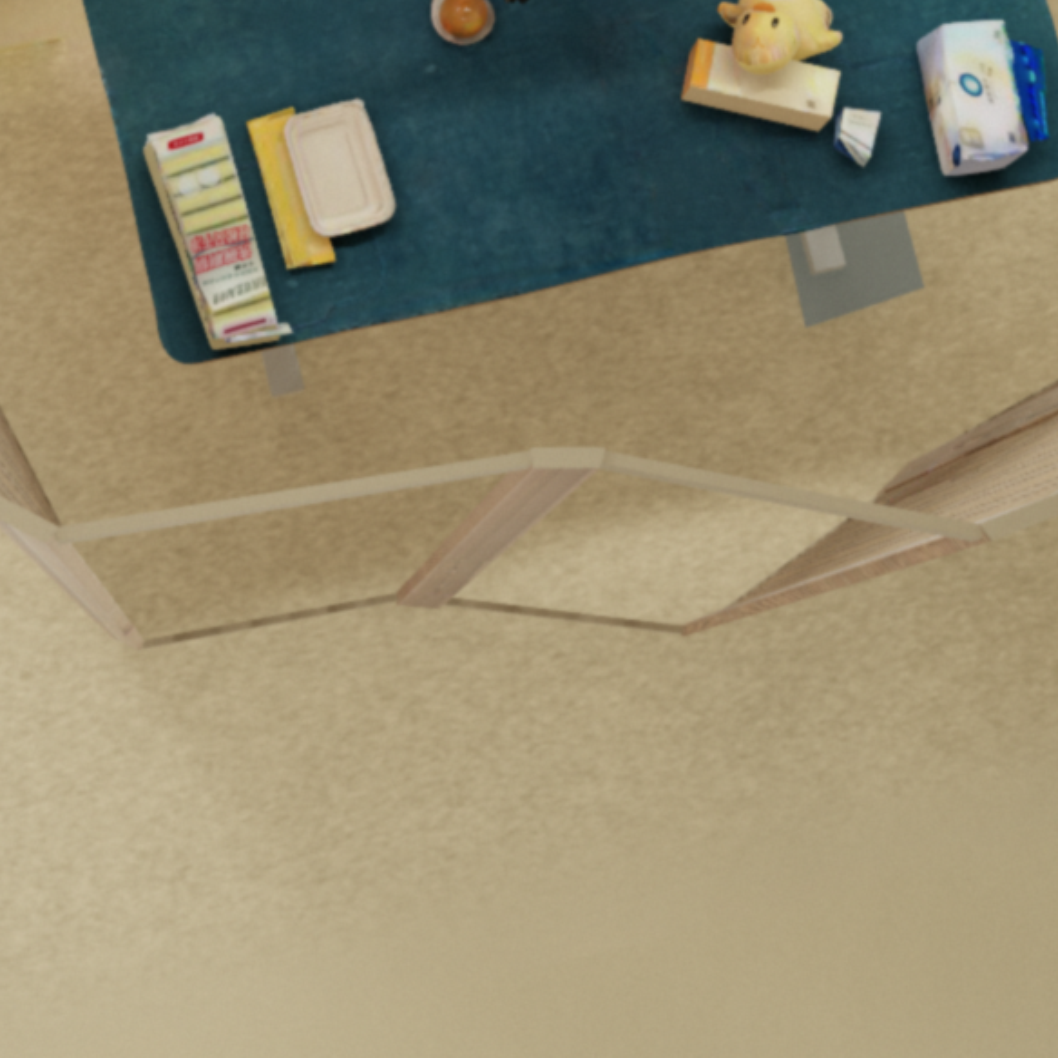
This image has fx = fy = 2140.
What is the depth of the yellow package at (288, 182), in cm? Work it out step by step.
Actual span ≈ 23.2 cm
Edges: (269, 114), (311, 264)
Span in pixels = √((311 - 269)² + (264 - 114)²) = 156 px
Depth = focal length × actual span / span in pixels = 2140 × 23.2 / 156 = 318.3 cm
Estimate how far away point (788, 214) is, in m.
3.136
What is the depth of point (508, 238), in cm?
311.7
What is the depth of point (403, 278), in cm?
310.4
